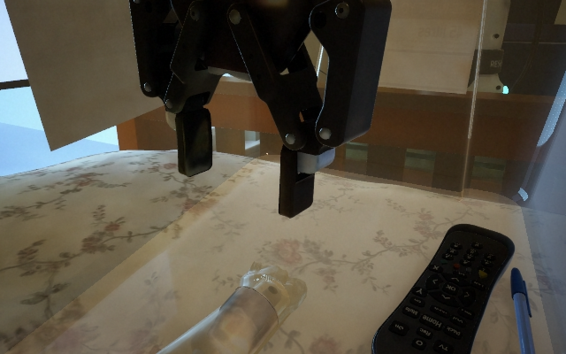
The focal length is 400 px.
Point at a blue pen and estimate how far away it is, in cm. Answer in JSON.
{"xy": [523, 334], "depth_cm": 26.8}
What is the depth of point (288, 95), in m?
0.177
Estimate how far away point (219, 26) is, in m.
0.189
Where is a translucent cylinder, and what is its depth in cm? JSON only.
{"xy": [246, 305], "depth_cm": 24.4}
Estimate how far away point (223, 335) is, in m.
0.229
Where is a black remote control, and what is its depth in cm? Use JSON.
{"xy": [463, 270], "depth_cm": 29.8}
